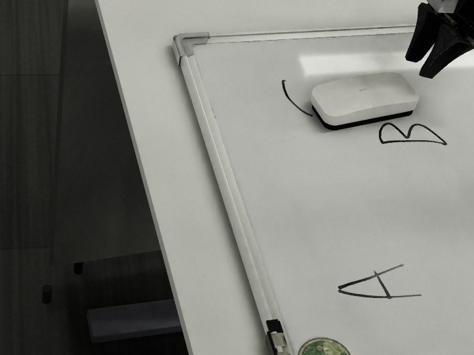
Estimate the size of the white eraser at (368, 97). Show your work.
Actual size ≈ 13.1 cm
Opposite edges: (312, 109), (413, 89)
Size in pixels = √((413 - 312)² + (109 - 89)²) = 103 px
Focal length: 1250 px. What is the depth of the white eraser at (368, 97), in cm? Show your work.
Distance = focal length × actual size / size in pixels = 1250 × 13.1 / 103 = 159.0 cm
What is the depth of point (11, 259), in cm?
225.6
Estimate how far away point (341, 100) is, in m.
1.493
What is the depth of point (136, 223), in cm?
222.0
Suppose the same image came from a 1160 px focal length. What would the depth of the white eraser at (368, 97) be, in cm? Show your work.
Distance = focal length × actual size / size in pixels = 1160 × 13.1 / 103 = 147.5 cm
